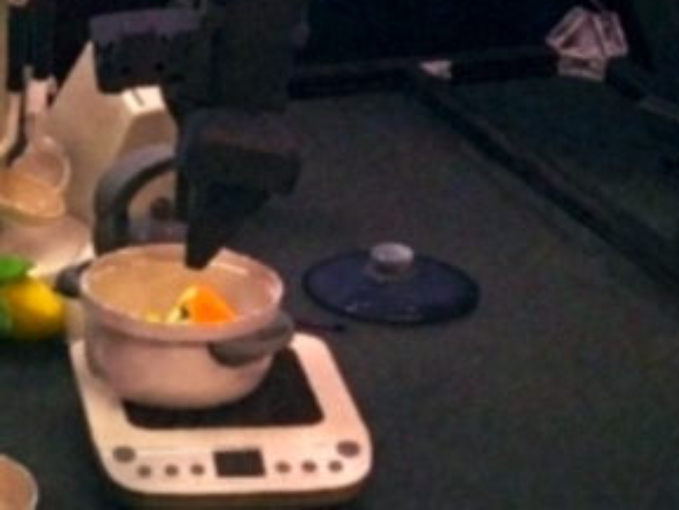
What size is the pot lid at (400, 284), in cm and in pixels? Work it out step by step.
Physical size ~ 11.4 cm
Opposite edges: (303, 284), (476, 284)
Apparent size = 476 - 303 = 173 px
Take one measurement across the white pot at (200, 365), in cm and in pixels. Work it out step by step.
Physical size ~ 11.9 cm
Opposite edges: (84, 326), (293, 326)
Apparent size = 293 - 84 = 209 px
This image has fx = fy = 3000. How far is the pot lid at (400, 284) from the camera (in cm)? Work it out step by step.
Distance from the camera = focal length * physical size / apparent size = 3000 * 11.4 / 173 = 197.7 cm
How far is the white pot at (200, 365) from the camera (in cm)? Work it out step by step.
Distance from the camera = focal length * physical size / apparent size = 3000 * 11.9 / 209 = 170.8 cm
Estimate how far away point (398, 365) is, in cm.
185.5
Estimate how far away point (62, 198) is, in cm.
203.2
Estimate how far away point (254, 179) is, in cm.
159.7
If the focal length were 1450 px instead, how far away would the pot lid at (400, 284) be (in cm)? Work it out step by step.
Distance from the camera = focal length * physical size / apparent size = 1450 * 11.4 / 173 = 95.5 cm
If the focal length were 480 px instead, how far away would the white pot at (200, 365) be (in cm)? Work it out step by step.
Distance from the camera = focal length * physical size / apparent size = 480 * 11.9 / 209 = 27.3 cm
